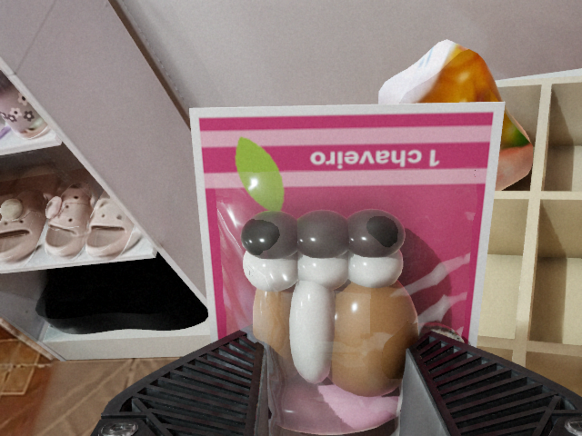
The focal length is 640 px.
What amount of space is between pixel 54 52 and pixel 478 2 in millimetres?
675

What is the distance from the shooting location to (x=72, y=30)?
985 mm

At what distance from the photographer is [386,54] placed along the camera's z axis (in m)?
1.16

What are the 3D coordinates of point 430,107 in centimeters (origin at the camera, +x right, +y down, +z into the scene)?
(2.7, -2.2, 12.6)

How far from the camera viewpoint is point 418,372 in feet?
0.38

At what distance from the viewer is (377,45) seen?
3.757 ft

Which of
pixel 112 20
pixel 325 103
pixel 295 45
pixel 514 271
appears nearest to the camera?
pixel 514 271

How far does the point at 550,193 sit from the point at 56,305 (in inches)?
55.85

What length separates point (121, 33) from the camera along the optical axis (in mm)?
1111

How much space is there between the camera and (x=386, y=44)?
1142 mm

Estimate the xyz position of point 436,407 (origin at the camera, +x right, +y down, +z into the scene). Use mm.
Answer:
(23, 30, 102)

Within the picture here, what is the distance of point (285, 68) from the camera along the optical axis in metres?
1.21

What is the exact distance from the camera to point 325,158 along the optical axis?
5.13 inches

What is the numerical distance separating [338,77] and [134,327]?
758mm

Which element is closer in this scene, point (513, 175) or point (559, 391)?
point (559, 391)

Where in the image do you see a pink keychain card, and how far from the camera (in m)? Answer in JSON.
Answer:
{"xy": [369, 196], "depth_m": 0.127}

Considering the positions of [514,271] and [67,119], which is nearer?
[514,271]

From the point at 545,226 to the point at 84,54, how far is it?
0.88 m
